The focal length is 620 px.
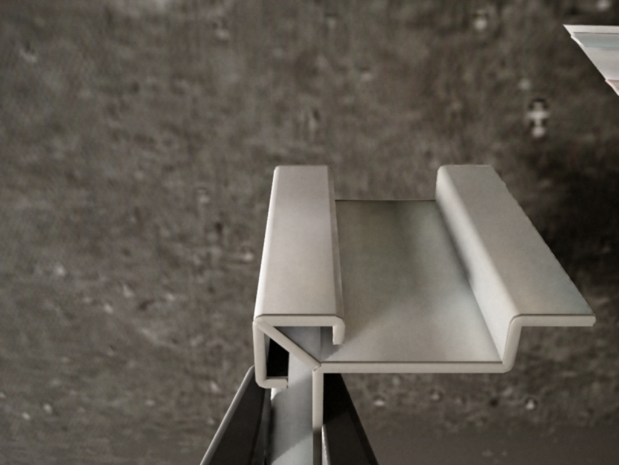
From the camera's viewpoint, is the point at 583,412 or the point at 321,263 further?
the point at 583,412

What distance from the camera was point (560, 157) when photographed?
20.5 centimetres

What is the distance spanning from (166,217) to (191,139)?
34 millimetres

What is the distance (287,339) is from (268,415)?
1.24 inches

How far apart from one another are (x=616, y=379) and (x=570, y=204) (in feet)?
0.269

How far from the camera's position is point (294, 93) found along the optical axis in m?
0.207

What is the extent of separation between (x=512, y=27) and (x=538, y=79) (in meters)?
0.019

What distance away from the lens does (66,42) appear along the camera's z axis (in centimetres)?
20.9

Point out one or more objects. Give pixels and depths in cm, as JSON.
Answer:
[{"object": "grey corner connector", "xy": [450, 254], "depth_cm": 11.9}]

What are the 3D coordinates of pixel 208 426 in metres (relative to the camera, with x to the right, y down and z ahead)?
(-0.047, 0.091, 0.289)

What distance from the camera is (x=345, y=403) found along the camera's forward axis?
0.334 feet

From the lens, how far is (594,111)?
19.7 centimetres

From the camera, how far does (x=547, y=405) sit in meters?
0.257

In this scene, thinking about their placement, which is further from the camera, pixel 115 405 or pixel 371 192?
pixel 115 405

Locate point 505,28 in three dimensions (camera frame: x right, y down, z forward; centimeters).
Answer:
(6.0, -6.2, 18.8)

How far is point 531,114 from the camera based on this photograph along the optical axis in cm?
20.0

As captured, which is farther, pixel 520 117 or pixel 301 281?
pixel 520 117

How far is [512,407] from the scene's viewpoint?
26.0cm
